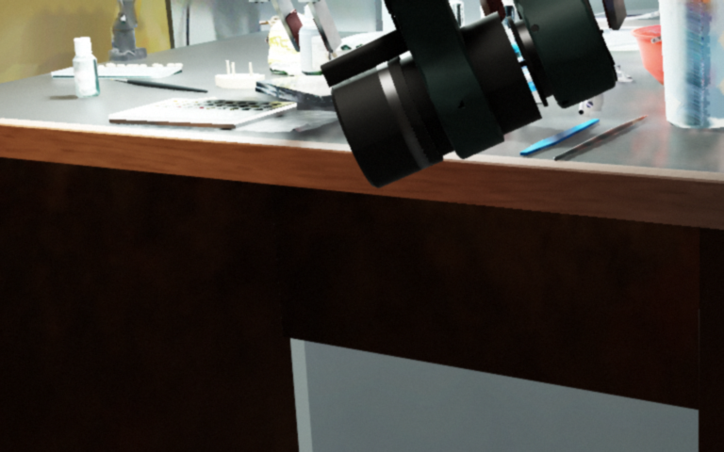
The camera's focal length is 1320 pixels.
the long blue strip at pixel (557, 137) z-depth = 1.0 m
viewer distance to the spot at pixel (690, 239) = 1.6 m
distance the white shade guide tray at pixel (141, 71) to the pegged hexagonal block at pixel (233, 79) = 0.2 m
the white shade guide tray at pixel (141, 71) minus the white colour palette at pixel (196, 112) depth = 0.3 m
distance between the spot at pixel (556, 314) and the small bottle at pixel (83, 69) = 0.7 m
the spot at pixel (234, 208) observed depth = 1.9 m
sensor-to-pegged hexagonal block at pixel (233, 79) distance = 1.4 m
